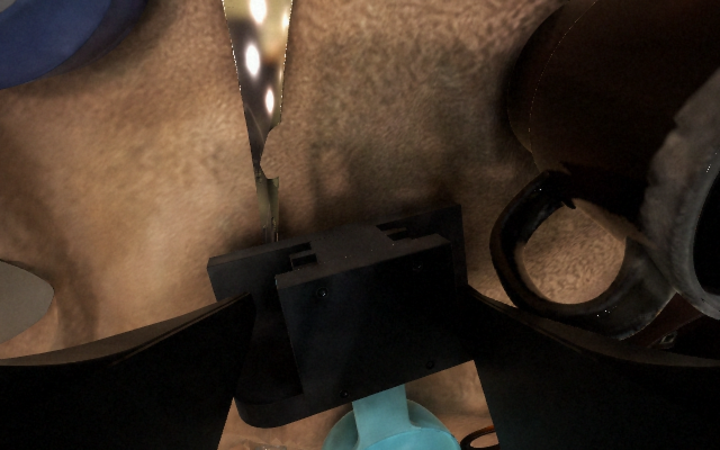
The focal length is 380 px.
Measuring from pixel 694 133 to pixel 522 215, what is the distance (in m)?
0.059

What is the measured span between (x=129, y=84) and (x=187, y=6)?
0.031 meters

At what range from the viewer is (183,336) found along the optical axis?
0.083m

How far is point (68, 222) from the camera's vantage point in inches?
5.56

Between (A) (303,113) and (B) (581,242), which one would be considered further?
(B) (581,242)

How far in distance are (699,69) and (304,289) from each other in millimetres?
98

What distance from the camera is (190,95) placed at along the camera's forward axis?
0.411 feet

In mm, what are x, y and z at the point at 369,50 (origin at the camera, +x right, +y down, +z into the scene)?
(3, -52, 114)

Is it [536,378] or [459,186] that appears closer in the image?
[536,378]

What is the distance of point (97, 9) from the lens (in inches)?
3.57

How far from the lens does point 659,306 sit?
0.085 m

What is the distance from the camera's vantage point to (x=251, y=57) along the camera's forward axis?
117 mm

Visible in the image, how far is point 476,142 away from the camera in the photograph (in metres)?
0.139

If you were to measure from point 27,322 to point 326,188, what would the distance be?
0.418ft

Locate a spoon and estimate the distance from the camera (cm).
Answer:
(252,30), 11.3 cm

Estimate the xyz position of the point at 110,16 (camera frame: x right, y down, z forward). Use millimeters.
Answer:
(-62, -52, 95)

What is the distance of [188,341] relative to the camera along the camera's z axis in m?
0.085

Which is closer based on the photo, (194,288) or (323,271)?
(323,271)
